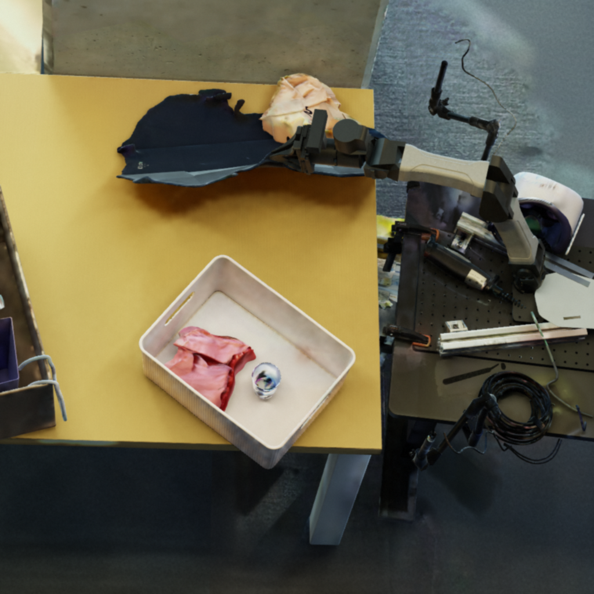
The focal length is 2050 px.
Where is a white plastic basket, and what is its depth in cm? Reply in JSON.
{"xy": [289, 408], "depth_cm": 446.2}
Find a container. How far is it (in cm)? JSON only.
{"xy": [7, 379], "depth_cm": 443.3}
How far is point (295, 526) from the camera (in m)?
5.133
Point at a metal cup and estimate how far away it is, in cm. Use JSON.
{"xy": [266, 381], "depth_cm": 447.7}
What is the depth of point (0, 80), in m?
4.752
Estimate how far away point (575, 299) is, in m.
4.595
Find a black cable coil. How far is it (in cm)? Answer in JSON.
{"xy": [535, 426], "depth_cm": 447.4}
